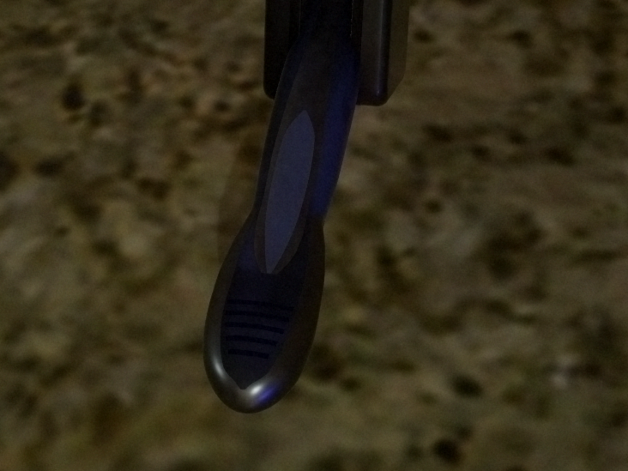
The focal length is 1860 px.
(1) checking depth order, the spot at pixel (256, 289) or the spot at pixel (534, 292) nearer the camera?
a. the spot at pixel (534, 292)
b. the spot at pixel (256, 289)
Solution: b. the spot at pixel (256, 289)
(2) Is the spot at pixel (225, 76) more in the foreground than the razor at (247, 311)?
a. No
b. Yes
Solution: a. No
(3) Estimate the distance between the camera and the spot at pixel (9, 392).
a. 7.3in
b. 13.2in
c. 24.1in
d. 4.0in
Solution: b. 13.2in
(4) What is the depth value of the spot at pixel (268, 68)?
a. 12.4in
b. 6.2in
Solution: a. 12.4in
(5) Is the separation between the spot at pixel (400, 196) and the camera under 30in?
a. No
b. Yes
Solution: b. Yes
